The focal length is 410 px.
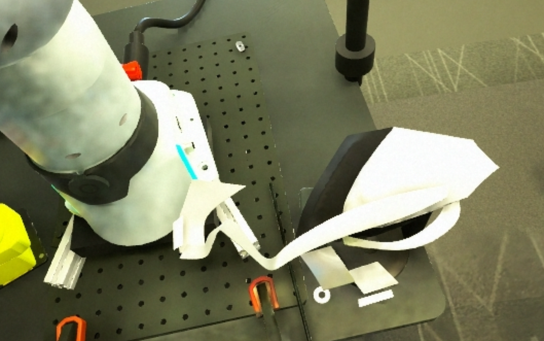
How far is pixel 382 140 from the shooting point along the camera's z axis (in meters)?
0.41

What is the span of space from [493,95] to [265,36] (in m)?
1.24

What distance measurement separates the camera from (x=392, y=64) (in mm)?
1738

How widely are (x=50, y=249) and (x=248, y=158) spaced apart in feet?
0.93

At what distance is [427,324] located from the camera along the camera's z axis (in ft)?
3.89

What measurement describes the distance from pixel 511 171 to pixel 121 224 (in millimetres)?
1383

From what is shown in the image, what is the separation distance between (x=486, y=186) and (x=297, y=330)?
1178mm

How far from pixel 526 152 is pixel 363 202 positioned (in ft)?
4.43

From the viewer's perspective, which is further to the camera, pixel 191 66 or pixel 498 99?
pixel 498 99

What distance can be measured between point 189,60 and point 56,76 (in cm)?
40.4

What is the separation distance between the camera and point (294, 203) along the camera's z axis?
20.77 inches

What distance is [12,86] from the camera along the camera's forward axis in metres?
0.28

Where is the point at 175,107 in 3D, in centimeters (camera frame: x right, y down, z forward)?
(-12.1, -7.9, 51.8)

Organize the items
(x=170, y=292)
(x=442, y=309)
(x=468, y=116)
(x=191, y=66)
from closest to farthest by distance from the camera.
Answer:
(x=442, y=309) < (x=170, y=292) < (x=191, y=66) < (x=468, y=116)

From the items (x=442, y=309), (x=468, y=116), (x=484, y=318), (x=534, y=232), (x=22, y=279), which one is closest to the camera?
(x=442, y=309)

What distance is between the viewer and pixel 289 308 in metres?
0.46

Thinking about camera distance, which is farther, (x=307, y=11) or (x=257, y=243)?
(x=307, y=11)

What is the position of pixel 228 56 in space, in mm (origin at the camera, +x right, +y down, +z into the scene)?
(-70, -185, 670)

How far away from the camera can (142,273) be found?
49.4 centimetres

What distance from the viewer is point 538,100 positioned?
1543mm

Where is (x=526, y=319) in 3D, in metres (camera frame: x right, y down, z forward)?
(0.728, 0.427, 1.161)

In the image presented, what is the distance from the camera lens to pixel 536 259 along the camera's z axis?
4.085 ft

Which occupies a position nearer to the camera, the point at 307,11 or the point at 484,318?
the point at 307,11
